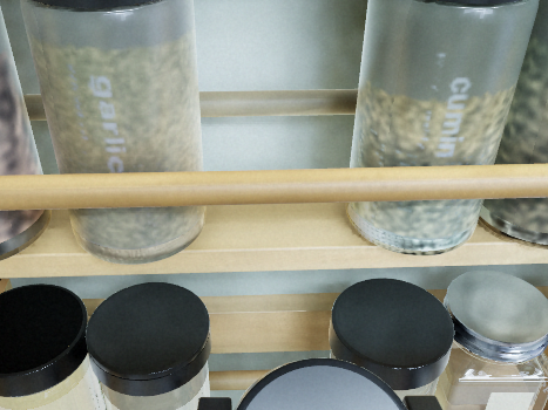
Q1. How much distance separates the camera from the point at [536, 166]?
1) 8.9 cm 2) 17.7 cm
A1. 2

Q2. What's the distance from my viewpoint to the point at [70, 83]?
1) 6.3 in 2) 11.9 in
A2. 1

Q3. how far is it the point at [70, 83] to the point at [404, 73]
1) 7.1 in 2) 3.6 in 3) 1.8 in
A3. 2

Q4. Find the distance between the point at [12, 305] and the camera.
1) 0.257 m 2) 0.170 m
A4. 1

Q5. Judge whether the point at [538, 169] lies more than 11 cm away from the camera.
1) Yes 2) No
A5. 1

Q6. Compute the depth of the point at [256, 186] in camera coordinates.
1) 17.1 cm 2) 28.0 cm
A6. 1

